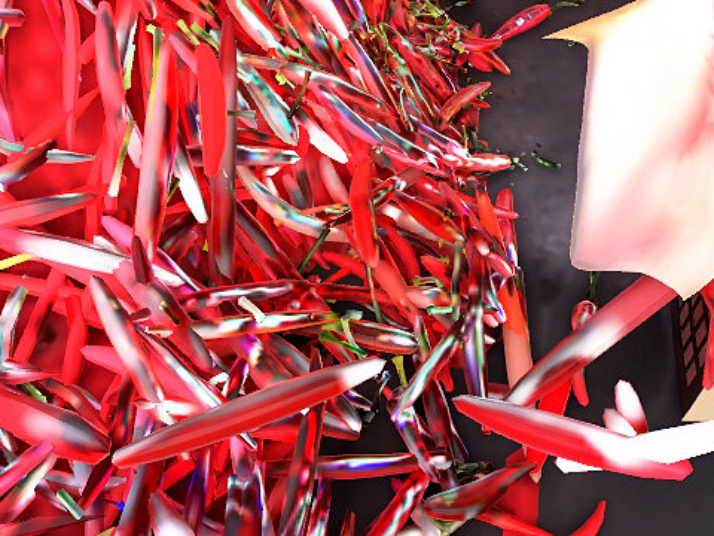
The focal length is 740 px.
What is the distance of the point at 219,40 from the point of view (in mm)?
623

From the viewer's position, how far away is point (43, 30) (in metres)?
0.59

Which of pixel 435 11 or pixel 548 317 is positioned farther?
pixel 435 11

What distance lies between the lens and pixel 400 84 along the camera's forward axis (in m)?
0.74

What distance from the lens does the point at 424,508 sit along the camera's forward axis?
1.722 feet

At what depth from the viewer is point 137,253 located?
55.9 cm

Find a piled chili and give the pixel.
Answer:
(363, 210)

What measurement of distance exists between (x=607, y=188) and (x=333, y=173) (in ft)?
0.85

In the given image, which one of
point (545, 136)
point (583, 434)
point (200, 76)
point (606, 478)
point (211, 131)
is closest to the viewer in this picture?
point (583, 434)

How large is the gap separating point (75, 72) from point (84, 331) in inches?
8.22

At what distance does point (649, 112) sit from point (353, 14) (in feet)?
1.00

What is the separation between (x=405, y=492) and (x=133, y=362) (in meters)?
0.22

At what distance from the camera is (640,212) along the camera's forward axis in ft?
1.68

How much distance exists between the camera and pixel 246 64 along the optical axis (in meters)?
0.63

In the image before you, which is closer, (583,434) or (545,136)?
(583,434)

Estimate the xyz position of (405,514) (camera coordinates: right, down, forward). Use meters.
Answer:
(0.034, 0.175, 0.529)

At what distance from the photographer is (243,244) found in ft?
2.19

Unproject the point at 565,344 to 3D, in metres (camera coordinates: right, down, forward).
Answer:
(0.141, 0.052, 0.507)
